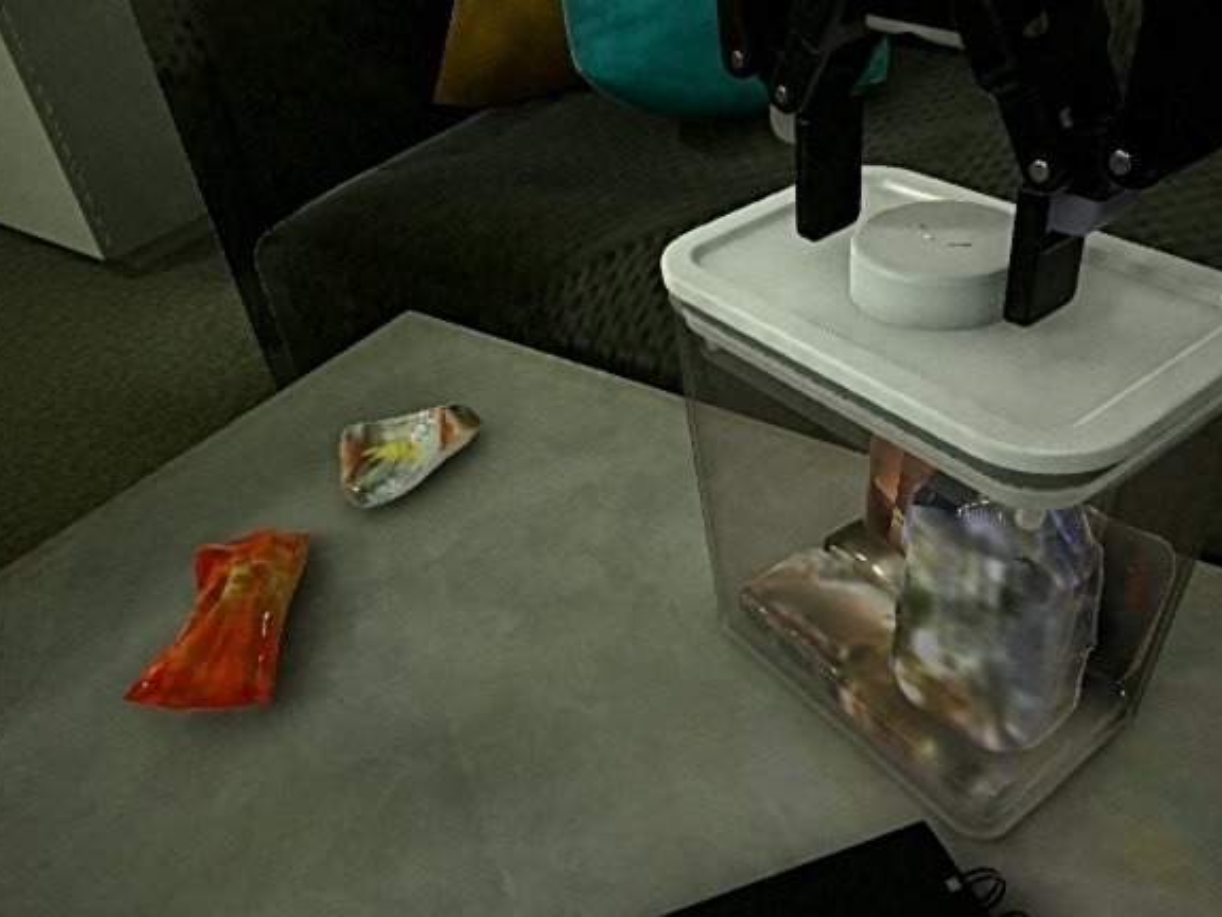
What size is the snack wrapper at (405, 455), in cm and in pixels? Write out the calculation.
Physical size ≈ 6.2 cm
Endpoints: (341, 469), (464, 444)
Apparent size = √((464 - 341)² + (469 - 444)²) = 126 px
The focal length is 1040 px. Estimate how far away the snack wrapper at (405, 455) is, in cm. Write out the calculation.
Distance from the camera = focal length · physical size / apparent size = 1040 · 6.2 / 126 = 51.2 cm
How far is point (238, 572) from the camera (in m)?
0.44
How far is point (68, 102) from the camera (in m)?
1.68
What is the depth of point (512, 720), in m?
0.40
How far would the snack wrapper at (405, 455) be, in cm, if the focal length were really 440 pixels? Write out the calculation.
Distance from the camera = focal length · physical size / apparent size = 440 · 6.2 / 126 = 21.7 cm
